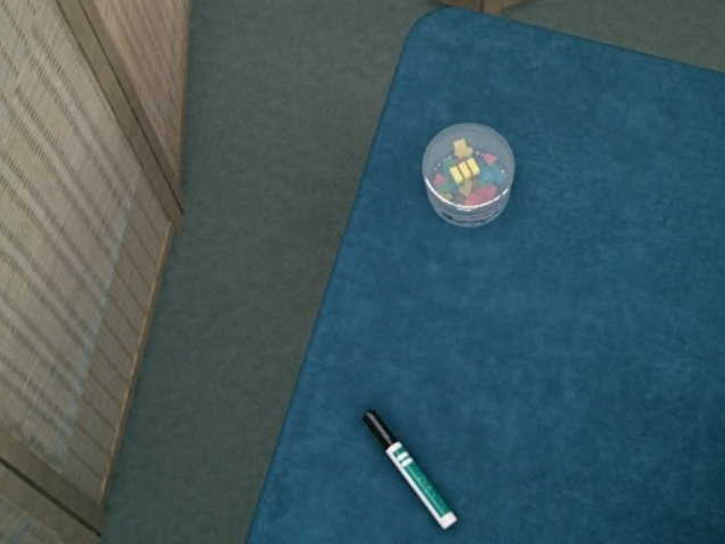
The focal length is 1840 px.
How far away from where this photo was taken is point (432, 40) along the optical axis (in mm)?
2074

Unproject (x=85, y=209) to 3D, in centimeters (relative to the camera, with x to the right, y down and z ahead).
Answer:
(-35.1, -8.0, 233.3)

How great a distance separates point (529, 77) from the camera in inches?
80.89

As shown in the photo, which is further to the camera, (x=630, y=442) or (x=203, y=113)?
(x=203, y=113)

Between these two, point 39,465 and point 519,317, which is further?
point 39,465

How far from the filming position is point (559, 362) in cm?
196.1

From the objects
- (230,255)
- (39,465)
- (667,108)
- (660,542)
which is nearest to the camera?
(660,542)

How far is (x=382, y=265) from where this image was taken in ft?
6.572

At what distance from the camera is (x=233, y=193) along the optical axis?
288.6 centimetres

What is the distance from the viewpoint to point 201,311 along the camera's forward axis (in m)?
2.835

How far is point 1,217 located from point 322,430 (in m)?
0.421

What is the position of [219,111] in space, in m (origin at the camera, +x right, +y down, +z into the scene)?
(-0.228, -0.255, 2.927)

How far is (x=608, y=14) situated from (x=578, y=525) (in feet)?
4.051

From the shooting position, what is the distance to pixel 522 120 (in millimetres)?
2041

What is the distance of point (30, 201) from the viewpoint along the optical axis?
2.095 m

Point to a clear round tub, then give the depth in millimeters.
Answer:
(460,177), 1947 millimeters

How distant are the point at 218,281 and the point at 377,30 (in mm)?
483

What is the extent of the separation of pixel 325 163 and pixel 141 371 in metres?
0.434
